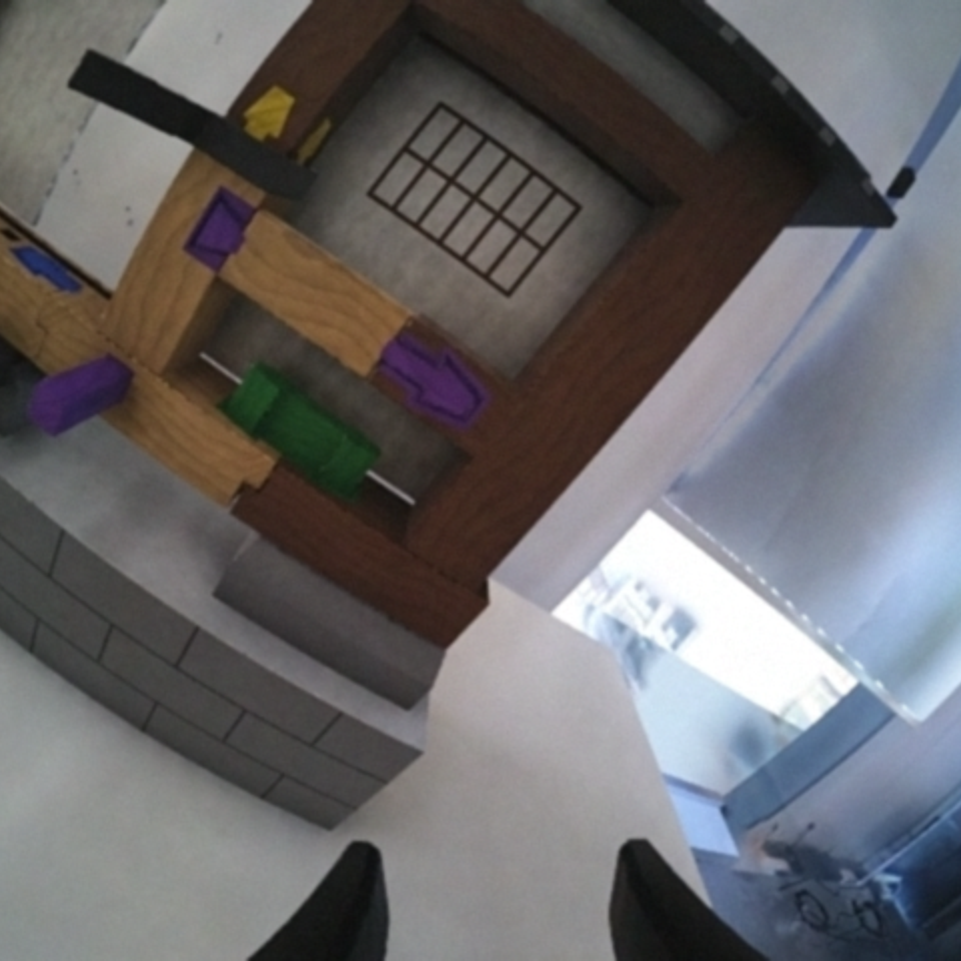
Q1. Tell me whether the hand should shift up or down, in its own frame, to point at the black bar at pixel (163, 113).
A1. For pointing at the black bar at pixel (163, 113), the required vertical shift in the end effector's frame is up.

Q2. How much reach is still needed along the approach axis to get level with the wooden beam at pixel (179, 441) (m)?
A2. Moving straight along its axis, the tool tip reaches the level of the wooden beam at pixel (179, 441) after 0.093 meters.

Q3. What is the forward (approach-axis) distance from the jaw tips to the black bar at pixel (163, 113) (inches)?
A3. The fingertips would come level with the black bar at pixel (163, 113) after a forward move of 2.0 inches.

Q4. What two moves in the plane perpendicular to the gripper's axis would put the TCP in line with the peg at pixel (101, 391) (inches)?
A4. To line the gripper up with the peg at pixel (101, 391) in its own frame, it should move 4.6 inches left and 3.7 inches up.

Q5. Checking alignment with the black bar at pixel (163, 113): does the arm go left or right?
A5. In the photo, the black bar at pixel (163, 113) is found to the left of the gripper.

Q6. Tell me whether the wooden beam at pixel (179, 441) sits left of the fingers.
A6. yep

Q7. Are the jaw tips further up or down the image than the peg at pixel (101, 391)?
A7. The jaw tips are further down in the image.

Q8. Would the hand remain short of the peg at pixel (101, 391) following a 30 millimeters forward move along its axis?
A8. yep

